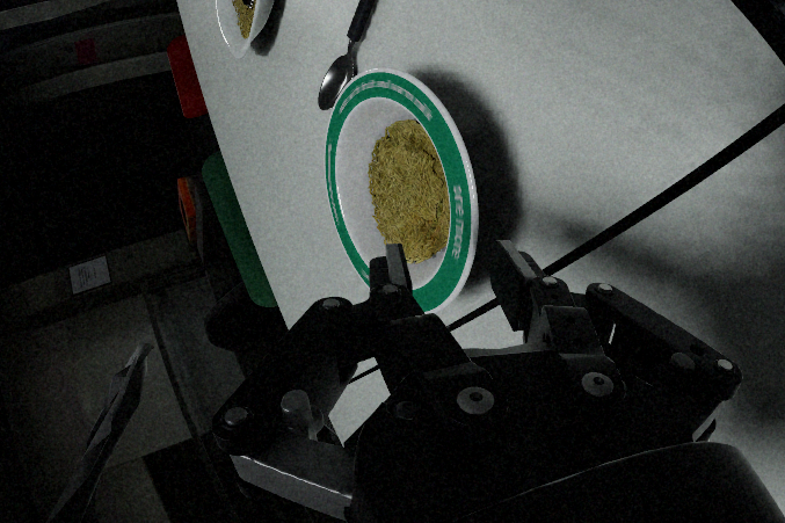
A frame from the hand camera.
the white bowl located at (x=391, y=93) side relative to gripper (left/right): left
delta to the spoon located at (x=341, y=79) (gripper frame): 5.8 cm to the left, then 7.8 cm up, then 23.6 cm forward
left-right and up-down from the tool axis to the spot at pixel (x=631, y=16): 8.5 cm to the right, then 11.6 cm up
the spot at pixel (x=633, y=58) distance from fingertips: 13.0 cm
